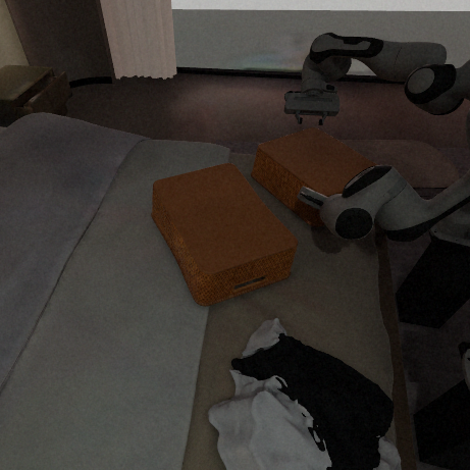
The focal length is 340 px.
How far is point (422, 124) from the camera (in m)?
2.322
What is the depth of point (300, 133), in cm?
126.7
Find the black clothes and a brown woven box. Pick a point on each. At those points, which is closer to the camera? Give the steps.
Black clothes: at (350, 396), depth ≈ 68.4 cm
Brown woven box: at (209, 213), depth ≈ 93.7 cm
Compare the depths: 68.4 < 93.7
Closer: black clothes
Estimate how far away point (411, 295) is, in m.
1.306
